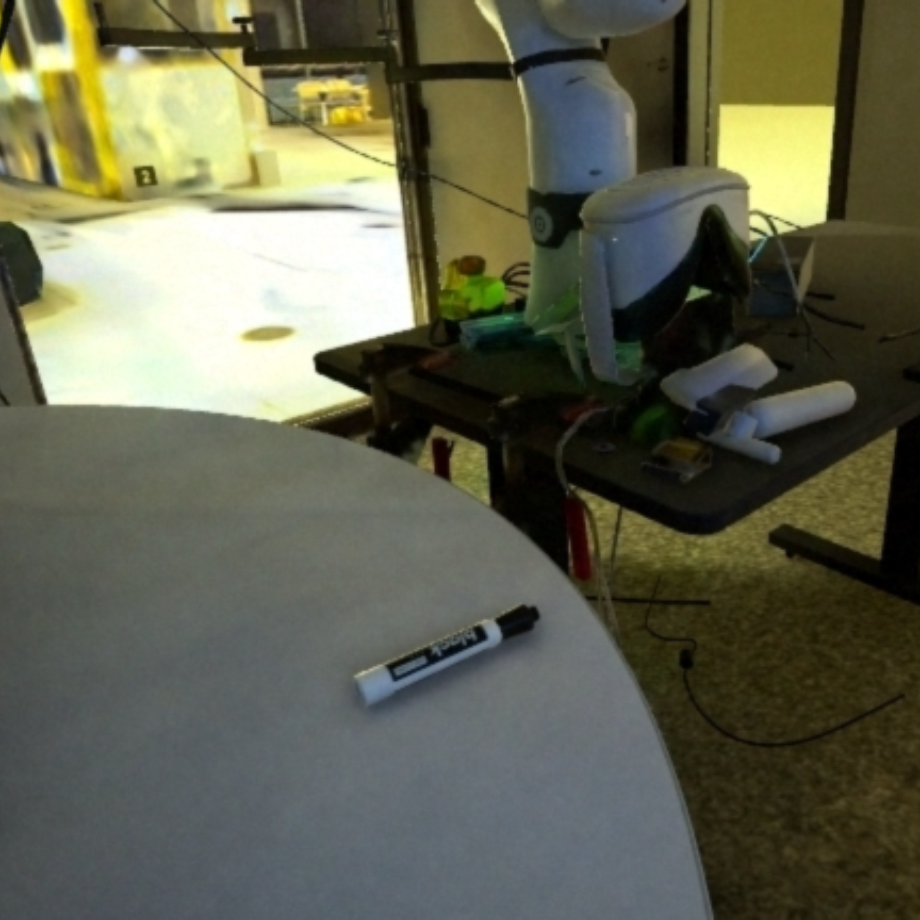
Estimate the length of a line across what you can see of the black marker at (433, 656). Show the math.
True size ≈ 9.2 cm
Endpoints: (356, 693), (497, 627)
Size in the image = sqrt((497 - 356)^2 + (693 - 627)^2) = 156 px
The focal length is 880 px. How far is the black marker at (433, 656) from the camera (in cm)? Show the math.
Depth = focal length * true size / size in the image = 880 * 9.2 / 156 = 51.9 cm
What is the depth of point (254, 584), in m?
0.625
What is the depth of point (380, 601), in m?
0.600
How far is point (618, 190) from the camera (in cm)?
70.8
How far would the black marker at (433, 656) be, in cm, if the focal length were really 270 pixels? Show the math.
Depth = focal length * true size / size in the image = 270 * 9.2 / 156 = 15.9 cm
